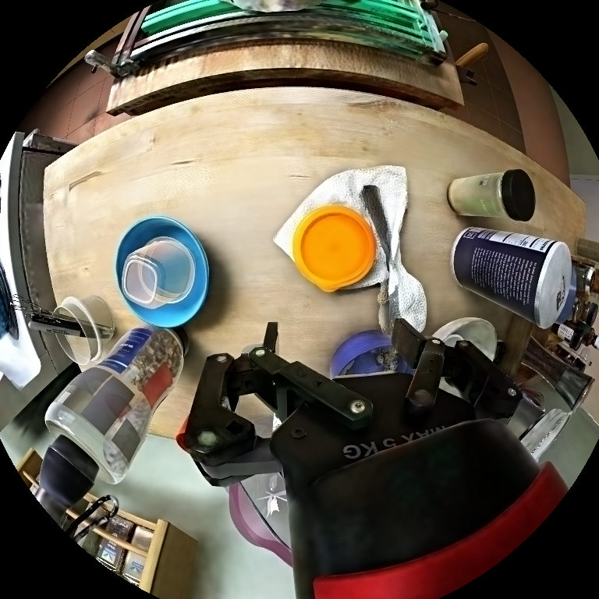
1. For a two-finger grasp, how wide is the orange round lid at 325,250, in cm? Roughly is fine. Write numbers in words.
Eight centimetres
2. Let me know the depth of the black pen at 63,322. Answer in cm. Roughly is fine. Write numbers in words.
Eighteen centimetres
